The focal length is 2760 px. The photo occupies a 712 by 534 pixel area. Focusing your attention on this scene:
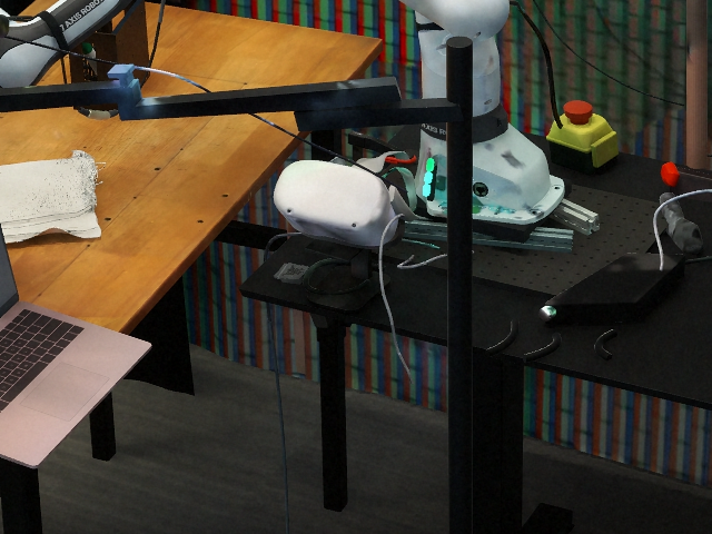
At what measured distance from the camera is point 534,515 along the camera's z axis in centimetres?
461.8

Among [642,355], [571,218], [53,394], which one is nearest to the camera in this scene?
[53,394]

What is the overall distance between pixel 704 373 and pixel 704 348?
63 mm

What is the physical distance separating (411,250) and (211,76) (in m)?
0.51

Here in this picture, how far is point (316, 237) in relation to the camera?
12.668 feet

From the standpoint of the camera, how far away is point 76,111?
421.8 centimetres

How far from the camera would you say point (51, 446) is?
134.50 inches

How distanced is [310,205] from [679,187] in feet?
2.15

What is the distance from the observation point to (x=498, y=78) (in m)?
3.99

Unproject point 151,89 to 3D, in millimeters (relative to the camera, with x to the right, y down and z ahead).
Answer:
(-316, -275, 4277)

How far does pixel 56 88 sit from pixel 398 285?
0.68 m

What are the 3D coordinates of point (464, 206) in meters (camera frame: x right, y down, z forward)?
(0.142, -0.079, 3.615)

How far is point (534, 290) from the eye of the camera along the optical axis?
12.852 ft

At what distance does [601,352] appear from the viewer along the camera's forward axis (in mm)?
3778

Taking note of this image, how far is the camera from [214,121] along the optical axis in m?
4.18

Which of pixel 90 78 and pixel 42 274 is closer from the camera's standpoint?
pixel 42 274

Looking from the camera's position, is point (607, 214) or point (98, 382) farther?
point (607, 214)
